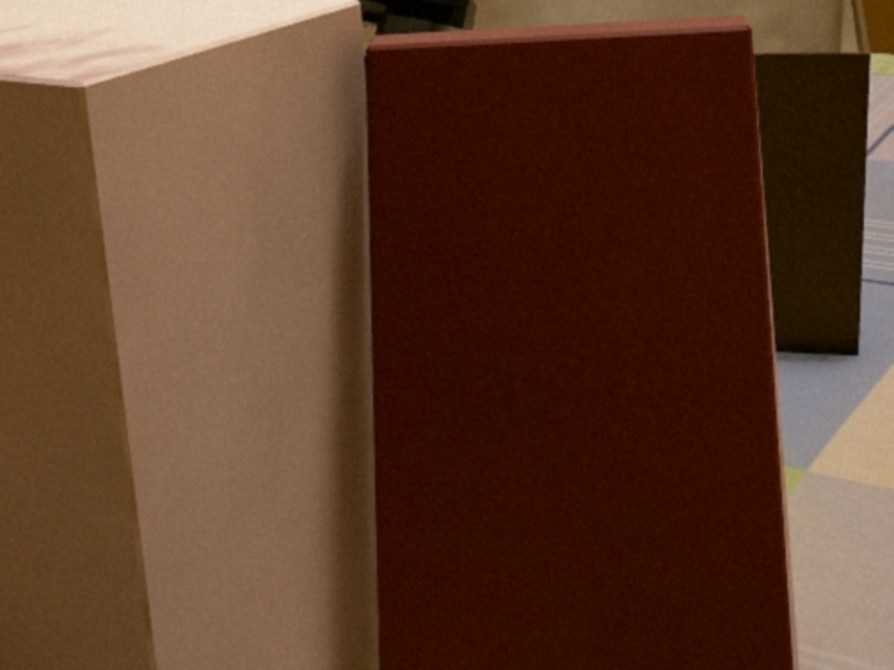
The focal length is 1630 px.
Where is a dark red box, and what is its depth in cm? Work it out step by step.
Position in the image: (638, 404)
Opposite edges: (371, 353), (774, 342)
Size in pixels = sqrt((774 - 371)**2 + (353 - 342)**2) = 403 px
True size ~ 9.6 cm
Depth = focal length * true size / size in pixels = 1630 * 9.6 / 403 = 38.8 cm
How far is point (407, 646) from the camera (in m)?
0.414
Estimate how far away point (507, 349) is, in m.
0.393
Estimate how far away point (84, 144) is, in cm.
32.1
